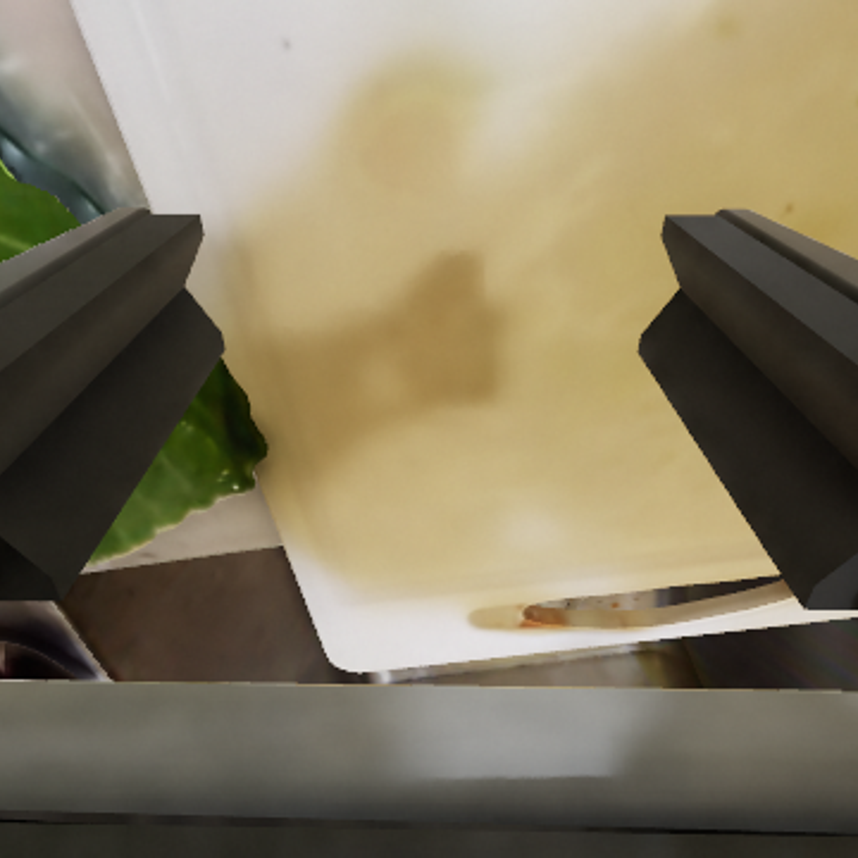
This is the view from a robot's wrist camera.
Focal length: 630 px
### gap between jaw tips and the spot at (44, 666)? Give it in inches.
11.6

### Left or right: which way must the jaws travel to line up with the spot at (530, 70)?
right

### How far laterally do the gripper fingers have to travel to be aligned with the spot at (494, 287)? Give it in inches. Count right as positive.
0.8

### Along the approach direction, how far must the gripper still advance to reach the spot at (494, 287)? Give it in inches.
3.6

